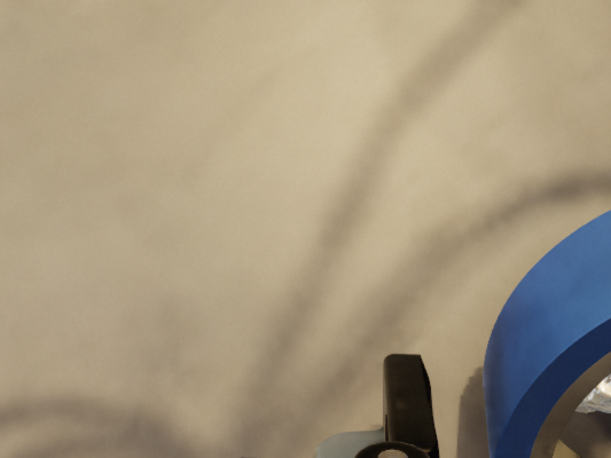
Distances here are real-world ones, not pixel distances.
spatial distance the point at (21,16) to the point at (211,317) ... 3.7 in
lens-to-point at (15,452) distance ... 8.4 in
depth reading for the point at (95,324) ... 8.5 in
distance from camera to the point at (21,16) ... 9.0 in
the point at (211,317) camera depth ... 8.4 in
